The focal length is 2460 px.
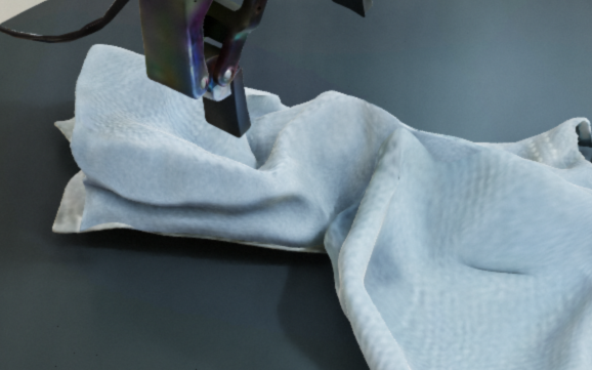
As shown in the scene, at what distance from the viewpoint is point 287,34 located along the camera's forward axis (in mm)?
1391

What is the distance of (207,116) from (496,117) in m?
0.262

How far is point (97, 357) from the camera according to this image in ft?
3.698

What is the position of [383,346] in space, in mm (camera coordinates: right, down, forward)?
(39, 72, 1100)

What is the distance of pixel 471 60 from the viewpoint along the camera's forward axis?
1.379 metres

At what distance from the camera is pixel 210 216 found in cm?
117.8

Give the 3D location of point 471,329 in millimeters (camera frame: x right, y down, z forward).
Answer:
(82, 67, 1148)

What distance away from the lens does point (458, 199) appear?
1169mm

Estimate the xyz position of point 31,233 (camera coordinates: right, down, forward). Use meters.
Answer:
(-0.130, 0.024, 1.208)

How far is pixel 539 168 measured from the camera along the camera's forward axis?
115.7cm

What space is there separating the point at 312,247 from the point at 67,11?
27.6cm

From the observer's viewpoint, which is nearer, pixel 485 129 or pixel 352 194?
pixel 352 194

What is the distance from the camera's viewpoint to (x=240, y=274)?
1.190m

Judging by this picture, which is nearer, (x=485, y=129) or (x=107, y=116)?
(x=107, y=116)

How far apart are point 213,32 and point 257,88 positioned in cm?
25.7

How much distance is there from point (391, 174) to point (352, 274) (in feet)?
0.203

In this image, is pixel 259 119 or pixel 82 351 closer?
pixel 82 351

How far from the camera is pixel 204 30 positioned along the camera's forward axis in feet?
3.557

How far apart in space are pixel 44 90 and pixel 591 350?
0.361 meters

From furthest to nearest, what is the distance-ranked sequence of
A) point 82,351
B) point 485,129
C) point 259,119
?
point 485,129, point 259,119, point 82,351

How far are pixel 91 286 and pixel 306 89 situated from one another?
8.70 inches

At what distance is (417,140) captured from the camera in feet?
3.822

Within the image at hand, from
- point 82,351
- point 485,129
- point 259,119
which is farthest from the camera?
point 485,129
